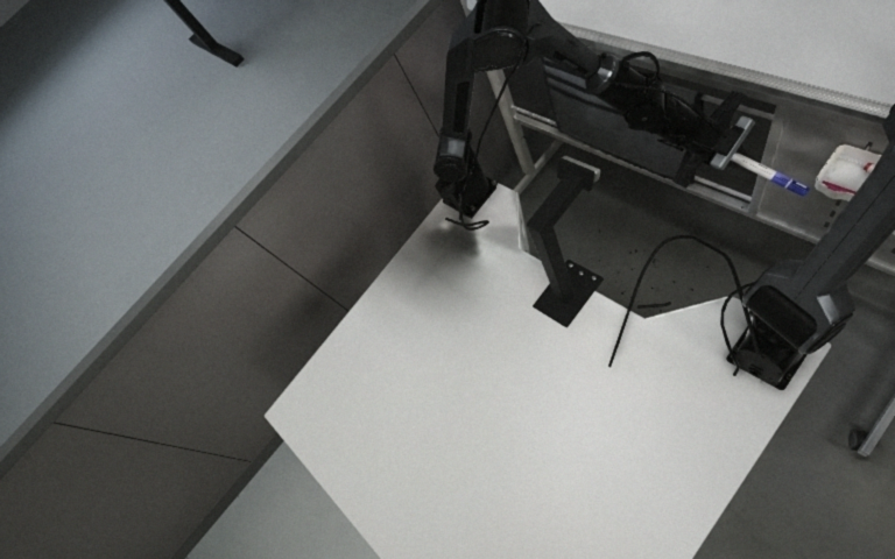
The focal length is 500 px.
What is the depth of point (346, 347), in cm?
100.1
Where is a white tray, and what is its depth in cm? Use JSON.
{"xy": [847, 168], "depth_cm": 86.2}
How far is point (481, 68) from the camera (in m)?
0.693
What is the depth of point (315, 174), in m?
1.314
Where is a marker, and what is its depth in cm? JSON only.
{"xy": [751, 165], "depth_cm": 84.6}
